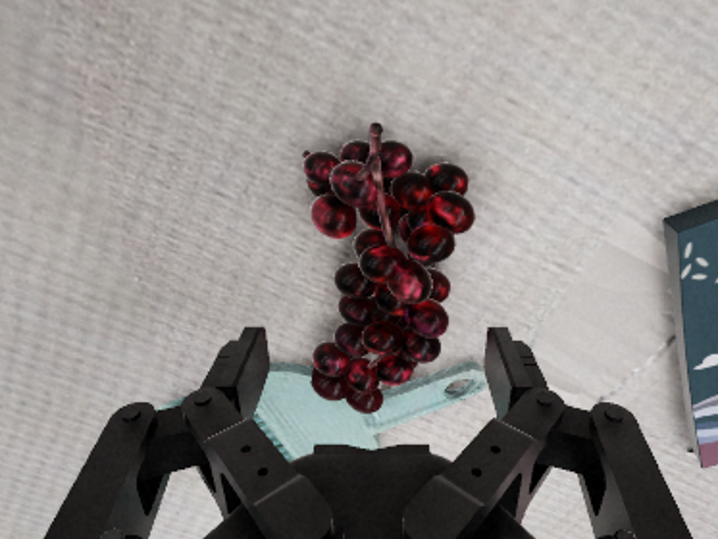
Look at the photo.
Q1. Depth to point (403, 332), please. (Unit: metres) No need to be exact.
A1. About 0.23 m.

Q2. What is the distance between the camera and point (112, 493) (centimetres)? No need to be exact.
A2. About 12 cm.

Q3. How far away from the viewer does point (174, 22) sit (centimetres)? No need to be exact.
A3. About 20 cm.

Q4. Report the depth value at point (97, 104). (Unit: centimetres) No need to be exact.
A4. About 22 cm.

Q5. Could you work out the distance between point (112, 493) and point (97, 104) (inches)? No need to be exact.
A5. About 7 in.

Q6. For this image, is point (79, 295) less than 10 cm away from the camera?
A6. Nope.

